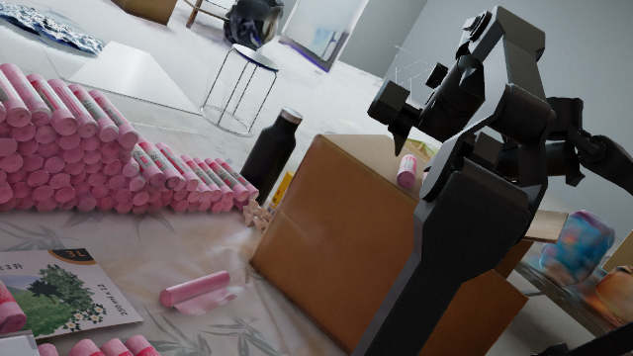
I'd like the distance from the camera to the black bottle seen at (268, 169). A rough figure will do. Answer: 109 cm
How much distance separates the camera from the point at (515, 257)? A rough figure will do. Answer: 105 cm
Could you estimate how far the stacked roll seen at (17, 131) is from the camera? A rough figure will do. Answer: 65 cm
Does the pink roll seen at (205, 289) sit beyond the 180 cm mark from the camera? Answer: no
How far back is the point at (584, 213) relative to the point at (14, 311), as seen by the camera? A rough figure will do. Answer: 142 cm
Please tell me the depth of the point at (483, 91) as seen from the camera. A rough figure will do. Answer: 61 cm
